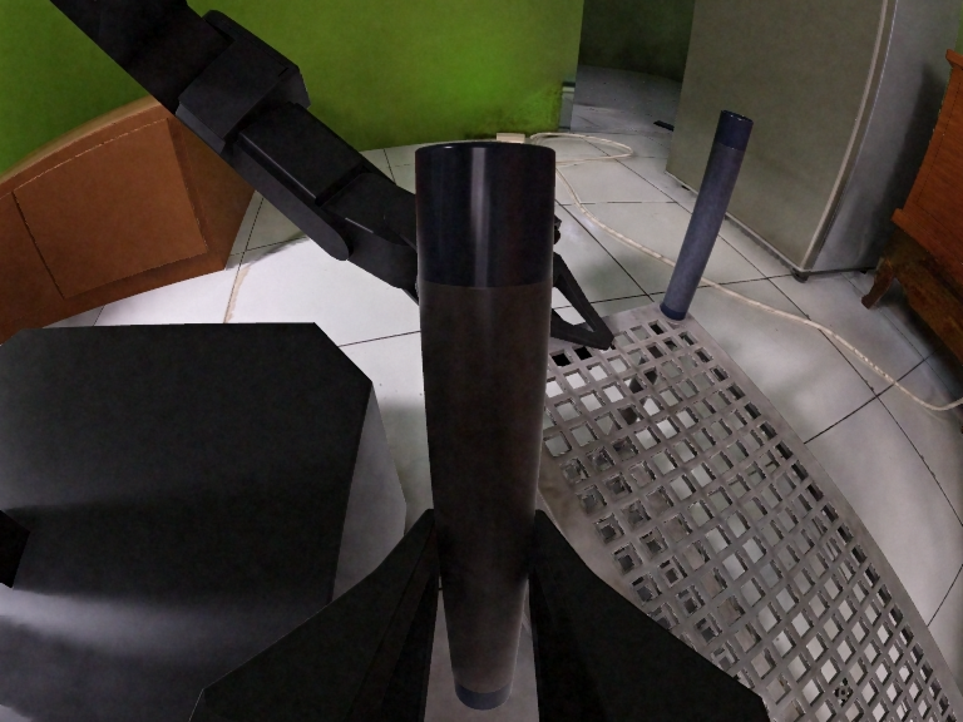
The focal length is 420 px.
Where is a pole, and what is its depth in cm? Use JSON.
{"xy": [485, 377], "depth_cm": 6.9}
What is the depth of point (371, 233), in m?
0.305
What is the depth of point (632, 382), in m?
0.402
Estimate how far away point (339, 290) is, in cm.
75.4
